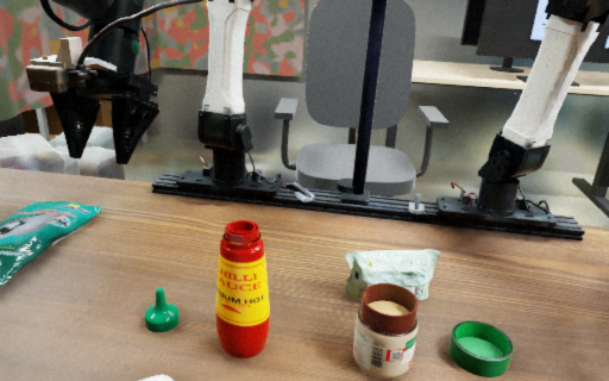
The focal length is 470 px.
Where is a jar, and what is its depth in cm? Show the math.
Location: (389, 342)
Edge pixels: (380, 377), (391, 283)
Span in the image = sqrt((391 - 380)^2 + (377 - 283)^2) = 95 px
Real span ≈ 10.0 cm
Depth = focal length * real span / span in the image = 470 * 10.0 / 95 = 49.5 cm
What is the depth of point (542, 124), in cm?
74.4
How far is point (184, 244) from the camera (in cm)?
75.5
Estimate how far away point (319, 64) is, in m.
2.055
